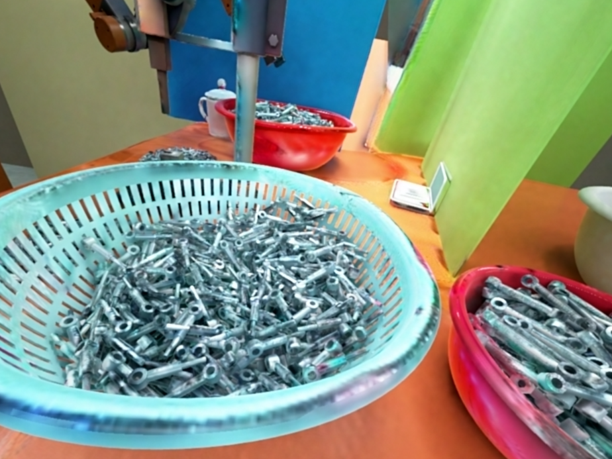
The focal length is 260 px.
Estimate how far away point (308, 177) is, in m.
0.308
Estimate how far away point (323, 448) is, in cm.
16.8
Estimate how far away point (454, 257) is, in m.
0.348
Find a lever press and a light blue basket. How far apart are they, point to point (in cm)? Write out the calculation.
Lever press: pixel (251, 10), depth ≈ 28.8 cm
Light blue basket: pixel (167, 420), depth ≈ 7.9 cm
Offset in the image plane ≈ 32.0 cm
Depth offset = 28.8 - 7.9 = 20.9 cm
Distance = sqrt(offset in the image plane^2 + depth offset^2) = sqrt(32.0^2 + 20.9^2) = 38.2 cm
